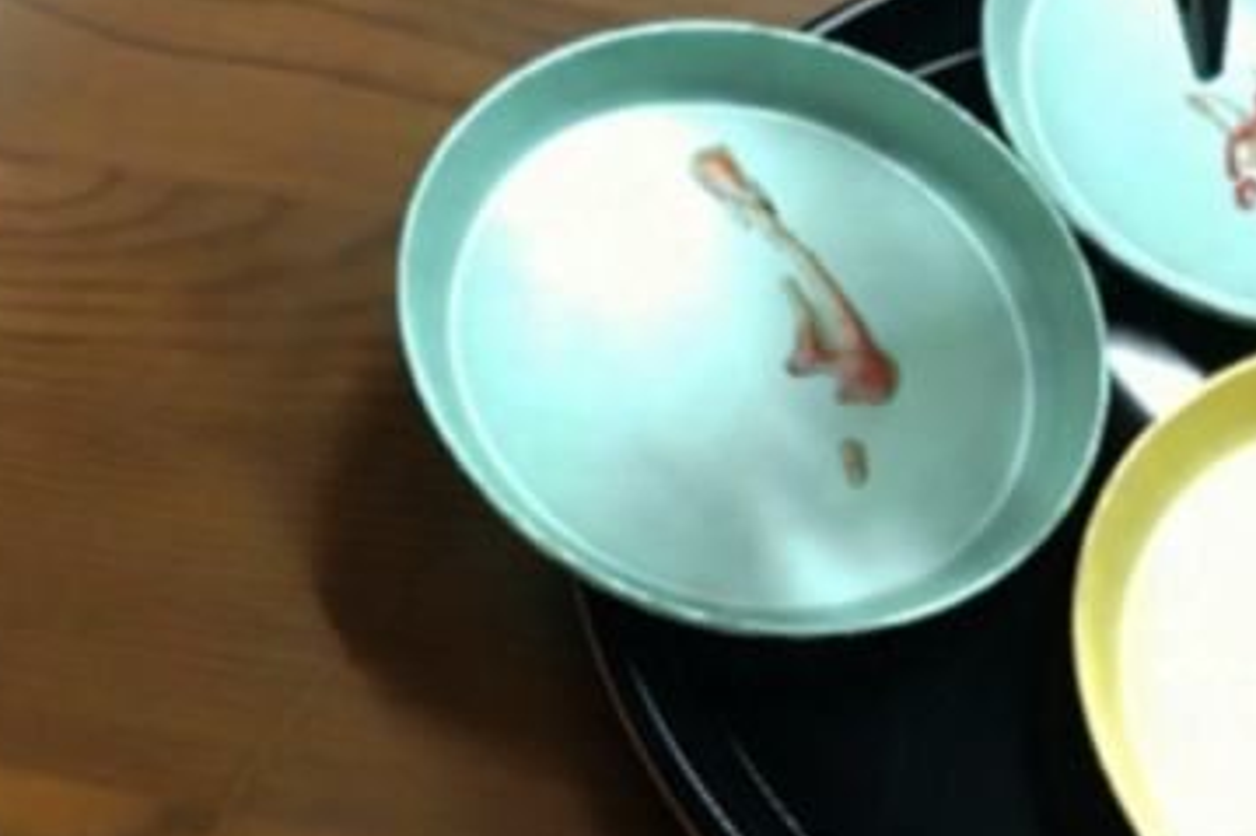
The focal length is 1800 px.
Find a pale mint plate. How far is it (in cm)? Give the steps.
Position in the image: (704, 334)
Opposite edges: (402, 330), (1105, 330)
Size in pixels = 1105 − 402 = 703 px
Physical size ≈ 18.5 cm
Depth = focal length × physical size / size in pixels = 1800 × 18.5 / 703 = 47.4 cm
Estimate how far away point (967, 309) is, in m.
0.493
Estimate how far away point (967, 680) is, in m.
0.433
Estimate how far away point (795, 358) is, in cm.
47.3
